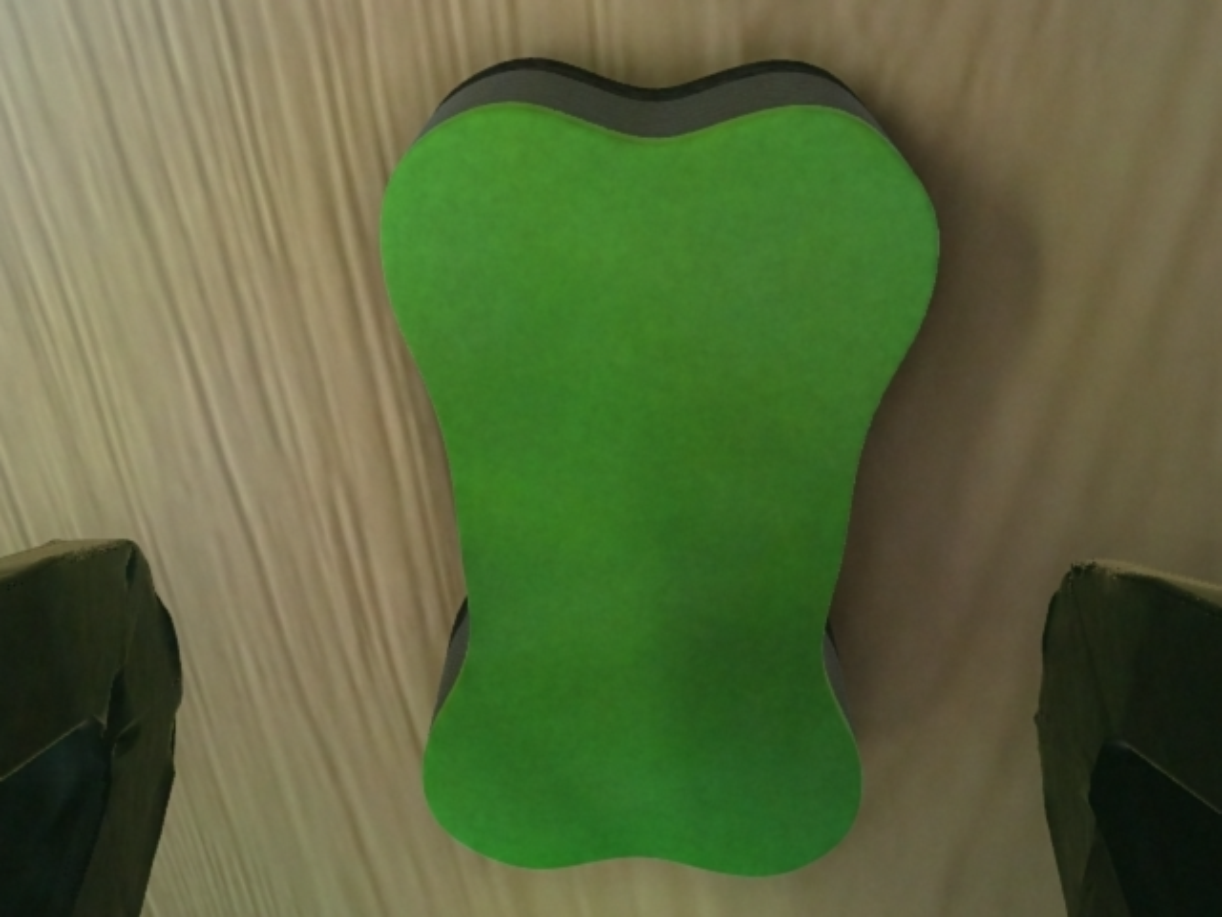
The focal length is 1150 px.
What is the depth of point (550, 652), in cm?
9.6
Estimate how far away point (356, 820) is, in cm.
13.2
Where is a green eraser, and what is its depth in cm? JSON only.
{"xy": [726, 377], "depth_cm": 8.4}
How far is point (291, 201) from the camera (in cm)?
9.9
